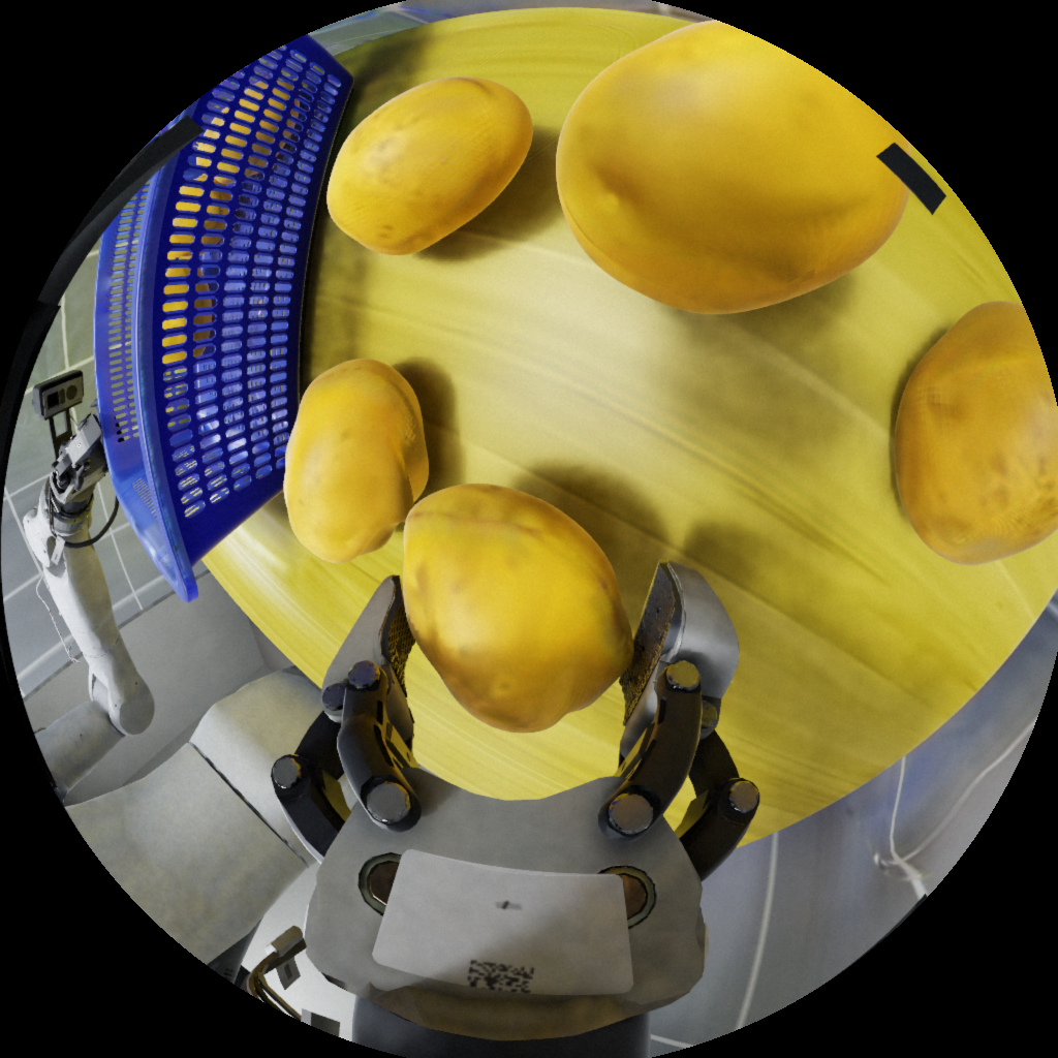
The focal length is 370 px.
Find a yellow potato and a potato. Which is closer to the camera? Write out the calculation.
Yellow potato: at (395, 175), depth ~ 6.5 cm
Potato: at (509, 639), depth ~ 8.9 cm
Comparison: 6.5 < 8.9
Closer to the camera: yellow potato
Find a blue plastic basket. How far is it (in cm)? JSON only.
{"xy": [141, 457], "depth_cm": 20.9}
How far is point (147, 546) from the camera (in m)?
0.148
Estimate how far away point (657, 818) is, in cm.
4.9
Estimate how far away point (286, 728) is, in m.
0.328
